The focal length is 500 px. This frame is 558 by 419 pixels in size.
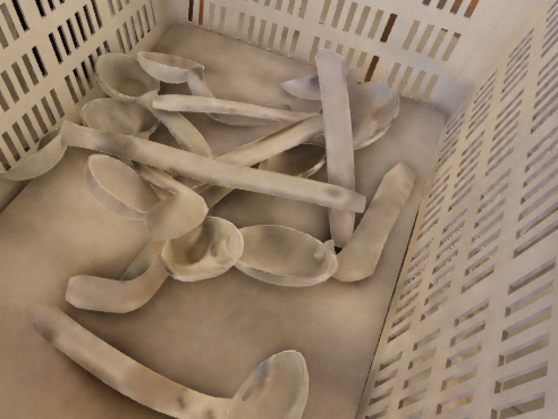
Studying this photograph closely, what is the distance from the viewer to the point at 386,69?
1.740 ft

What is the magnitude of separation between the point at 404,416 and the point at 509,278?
9.4 cm

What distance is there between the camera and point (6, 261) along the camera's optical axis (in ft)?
1.21

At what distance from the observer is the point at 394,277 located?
410 mm

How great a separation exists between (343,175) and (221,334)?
0.17 metres

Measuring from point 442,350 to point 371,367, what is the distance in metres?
0.10

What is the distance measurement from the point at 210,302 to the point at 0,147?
213 millimetres

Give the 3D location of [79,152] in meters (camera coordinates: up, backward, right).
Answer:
(0.051, -0.439, -0.181)

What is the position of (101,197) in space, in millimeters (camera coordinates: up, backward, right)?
(9, -343, -125)

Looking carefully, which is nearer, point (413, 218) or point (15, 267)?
point (15, 267)

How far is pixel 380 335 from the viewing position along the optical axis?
0.39m

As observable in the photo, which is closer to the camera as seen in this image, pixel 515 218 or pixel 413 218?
pixel 515 218

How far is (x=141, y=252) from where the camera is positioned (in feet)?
1.26

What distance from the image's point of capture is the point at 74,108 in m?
0.46

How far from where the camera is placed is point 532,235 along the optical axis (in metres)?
0.26

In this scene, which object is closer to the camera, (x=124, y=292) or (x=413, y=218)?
(x=124, y=292)

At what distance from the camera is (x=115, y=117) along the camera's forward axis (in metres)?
0.46
